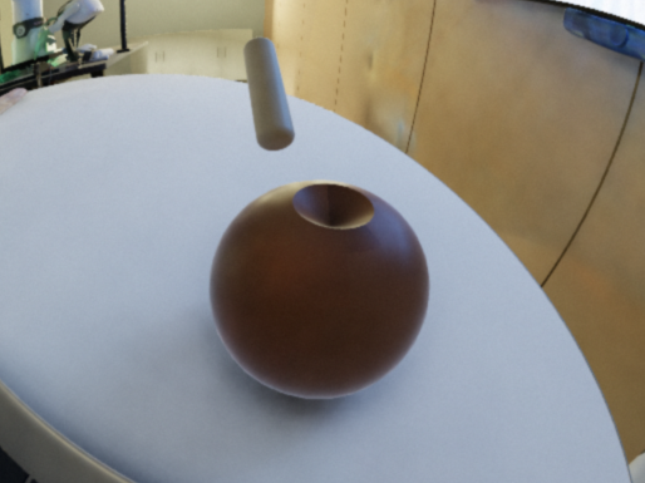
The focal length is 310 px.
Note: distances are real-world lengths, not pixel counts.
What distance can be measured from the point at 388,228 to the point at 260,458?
7.2cm

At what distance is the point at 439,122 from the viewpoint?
1.203 metres

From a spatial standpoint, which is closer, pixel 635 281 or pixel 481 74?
pixel 635 281

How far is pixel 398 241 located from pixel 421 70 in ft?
4.763

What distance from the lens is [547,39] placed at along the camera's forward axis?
63.7 centimetres

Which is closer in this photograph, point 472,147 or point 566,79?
point 566,79

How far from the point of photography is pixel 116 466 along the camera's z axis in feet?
0.197

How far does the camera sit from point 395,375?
0.332 ft

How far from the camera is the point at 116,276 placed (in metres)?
0.116

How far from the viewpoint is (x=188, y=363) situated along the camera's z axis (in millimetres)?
94

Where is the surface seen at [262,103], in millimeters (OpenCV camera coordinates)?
(-18, -42, 87)

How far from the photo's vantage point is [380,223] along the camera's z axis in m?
0.071

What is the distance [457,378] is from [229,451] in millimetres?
81

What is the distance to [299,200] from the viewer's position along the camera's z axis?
7.4 cm

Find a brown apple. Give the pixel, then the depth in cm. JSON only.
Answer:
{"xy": [277, 310], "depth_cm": 6.1}

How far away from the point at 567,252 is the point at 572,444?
37.22 inches

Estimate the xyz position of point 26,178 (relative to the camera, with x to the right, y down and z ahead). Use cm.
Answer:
(-23.6, -4.8, 16.6)

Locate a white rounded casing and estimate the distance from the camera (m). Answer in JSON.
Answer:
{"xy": [82, 9], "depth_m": 0.505}

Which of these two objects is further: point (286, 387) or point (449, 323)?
point (449, 323)
